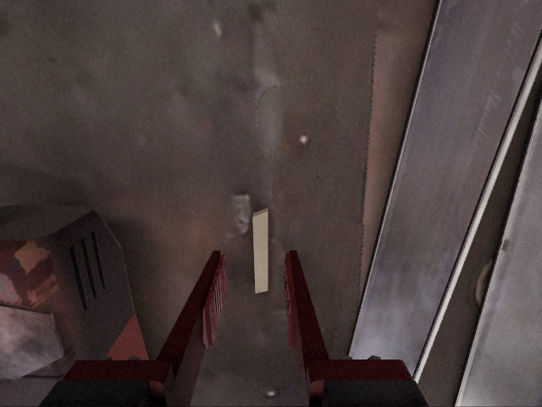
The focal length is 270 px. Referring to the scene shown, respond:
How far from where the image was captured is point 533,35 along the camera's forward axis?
0.342 feet

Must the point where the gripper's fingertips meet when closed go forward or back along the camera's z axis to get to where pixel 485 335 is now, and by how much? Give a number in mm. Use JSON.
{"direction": "forward", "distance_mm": 27}

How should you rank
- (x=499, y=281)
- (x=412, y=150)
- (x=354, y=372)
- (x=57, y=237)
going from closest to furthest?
(x=354, y=372) < (x=57, y=237) < (x=412, y=150) < (x=499, y=281)

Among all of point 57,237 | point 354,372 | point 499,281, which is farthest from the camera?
point 499,281

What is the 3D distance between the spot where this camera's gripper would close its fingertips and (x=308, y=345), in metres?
0.066

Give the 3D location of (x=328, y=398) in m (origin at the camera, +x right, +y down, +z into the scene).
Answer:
(0.014, 0.046, 0.065)

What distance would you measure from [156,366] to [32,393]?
0.330ft

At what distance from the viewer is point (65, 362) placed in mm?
118

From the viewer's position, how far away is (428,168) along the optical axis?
5.31 inches

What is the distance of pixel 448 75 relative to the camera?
0.123 metres

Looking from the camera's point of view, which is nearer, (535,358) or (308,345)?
(308,345)

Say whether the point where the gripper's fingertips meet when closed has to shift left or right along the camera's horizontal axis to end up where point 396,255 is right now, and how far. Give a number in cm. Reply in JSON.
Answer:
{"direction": "right", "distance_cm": 7.9}

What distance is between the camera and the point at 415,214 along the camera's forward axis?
14.3 cm

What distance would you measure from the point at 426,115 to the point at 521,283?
0.382 ft

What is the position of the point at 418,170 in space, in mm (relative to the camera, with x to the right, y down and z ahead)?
(75, -16, 138)

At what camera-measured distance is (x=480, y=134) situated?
120mm

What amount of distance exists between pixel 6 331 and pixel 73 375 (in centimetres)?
6.9

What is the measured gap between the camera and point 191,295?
111 mm

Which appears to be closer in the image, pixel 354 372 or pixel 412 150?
pixel 354 372

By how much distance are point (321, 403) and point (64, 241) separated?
107 millimetres

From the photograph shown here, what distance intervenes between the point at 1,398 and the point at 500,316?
26.9cm

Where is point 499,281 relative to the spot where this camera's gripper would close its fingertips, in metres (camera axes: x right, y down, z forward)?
(0.146, 0.011, 0.014)

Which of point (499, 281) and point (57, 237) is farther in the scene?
point (499, 281)

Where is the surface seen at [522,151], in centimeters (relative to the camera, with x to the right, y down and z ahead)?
(13.1, -2.7, 14.1)

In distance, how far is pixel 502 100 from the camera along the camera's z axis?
113 mm

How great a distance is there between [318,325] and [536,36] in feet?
0.446

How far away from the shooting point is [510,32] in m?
0.108
